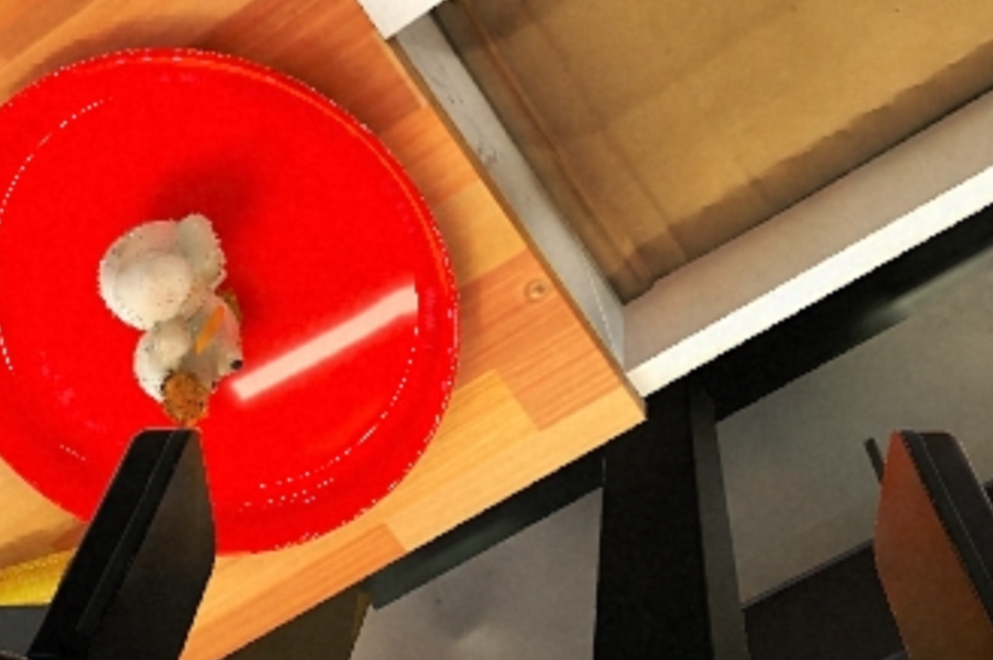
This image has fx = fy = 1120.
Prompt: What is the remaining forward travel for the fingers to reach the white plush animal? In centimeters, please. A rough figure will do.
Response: About 16 cm, forward only.

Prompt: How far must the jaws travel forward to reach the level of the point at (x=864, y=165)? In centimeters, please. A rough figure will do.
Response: Estimated 29 cm.

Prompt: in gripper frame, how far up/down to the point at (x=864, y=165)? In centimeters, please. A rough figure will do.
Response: Go 9 cm down.

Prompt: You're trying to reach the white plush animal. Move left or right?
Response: Hmm, left.

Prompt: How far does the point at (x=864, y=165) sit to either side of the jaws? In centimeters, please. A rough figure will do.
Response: About 13 cm to the right.

